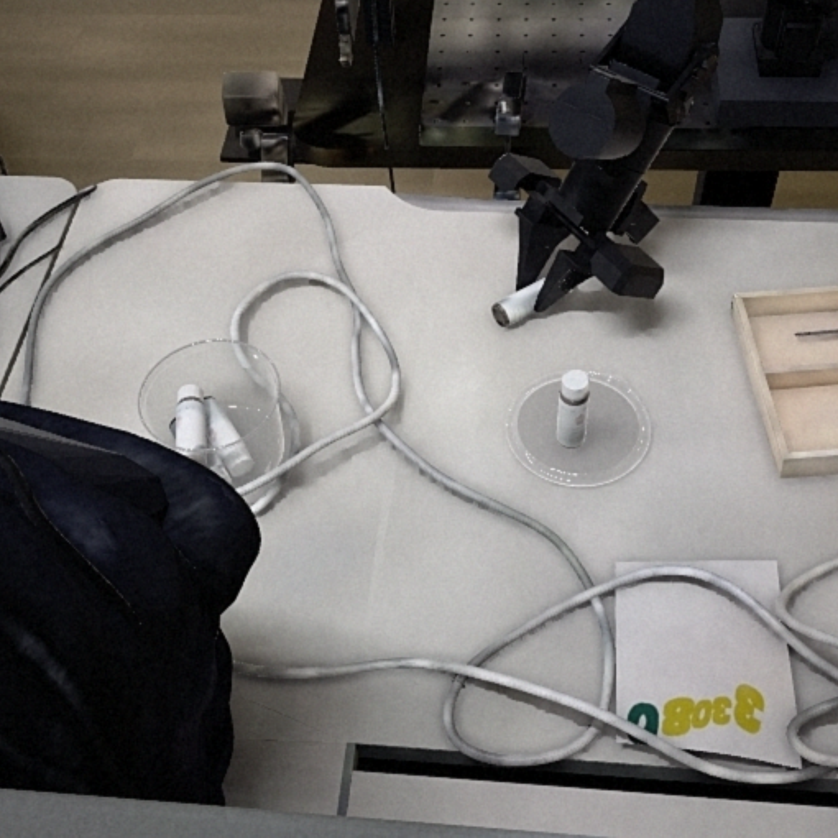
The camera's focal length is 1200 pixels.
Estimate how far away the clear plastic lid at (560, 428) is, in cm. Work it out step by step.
Real span: about 12.2 cm
Endpoints: (504, 428), (650, 428)
Apparent span = 650 - 504 = 146 px
Depth = focal length * real span / apparent span = 1200 * 12.2 / 146 = 100.3 cm
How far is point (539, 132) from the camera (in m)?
1.218
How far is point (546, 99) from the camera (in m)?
1.241
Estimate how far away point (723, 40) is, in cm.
123.7
